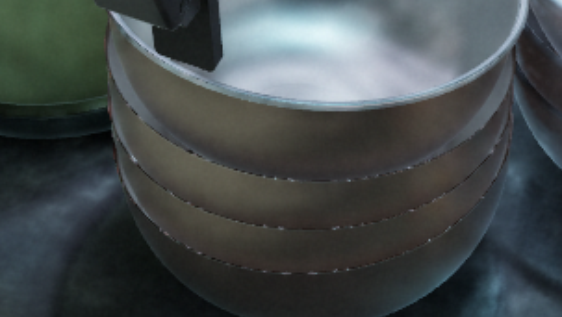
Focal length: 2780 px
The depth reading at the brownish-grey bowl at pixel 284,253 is 0.959 m.
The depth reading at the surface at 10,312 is 1.045 m.
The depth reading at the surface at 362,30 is 1.035 m.
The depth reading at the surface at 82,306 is 1.044 m.
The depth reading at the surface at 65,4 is 1.059 m.
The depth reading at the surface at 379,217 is 0.954 m.
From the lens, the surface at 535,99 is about 1.013 m away.
